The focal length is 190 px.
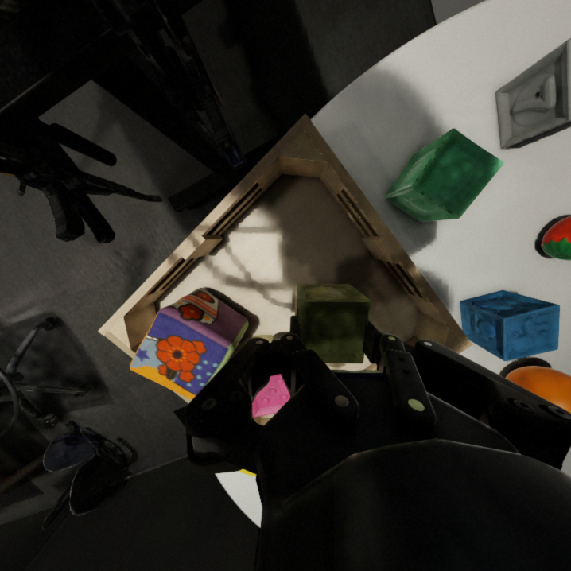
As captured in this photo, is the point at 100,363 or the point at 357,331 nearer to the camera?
the point at 357,331

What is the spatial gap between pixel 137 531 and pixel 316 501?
176.7cm

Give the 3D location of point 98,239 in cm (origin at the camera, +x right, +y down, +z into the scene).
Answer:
(-27.2, -6.7, 28.6)

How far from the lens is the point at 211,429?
0.065 m

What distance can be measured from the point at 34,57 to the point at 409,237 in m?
0.395

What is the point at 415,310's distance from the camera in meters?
0.242

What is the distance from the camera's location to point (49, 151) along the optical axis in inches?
9.34

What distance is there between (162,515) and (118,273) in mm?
1301

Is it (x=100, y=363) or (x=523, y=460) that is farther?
(x=100, y=363)

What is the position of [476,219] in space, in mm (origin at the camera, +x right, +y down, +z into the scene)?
(221, -76, 217)

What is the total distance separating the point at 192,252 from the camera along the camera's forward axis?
0.609 ft

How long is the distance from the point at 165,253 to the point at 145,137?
19.84 inches

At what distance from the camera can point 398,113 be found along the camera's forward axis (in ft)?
0.640

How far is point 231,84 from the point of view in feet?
2.625

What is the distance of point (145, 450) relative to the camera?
1.335 meters

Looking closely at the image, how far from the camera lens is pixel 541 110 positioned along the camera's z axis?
163mm

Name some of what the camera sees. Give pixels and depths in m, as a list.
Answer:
- grey block (569, 88): 0.143 m
- green block (342, 307): 0.142 m
- swivel chair (13, 390): 0.929 m
- blue block (527, 324): 0.192 m
- small red fruit (568, 237): 0.190 m

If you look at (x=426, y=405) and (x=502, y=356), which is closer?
(x=426, y=405)
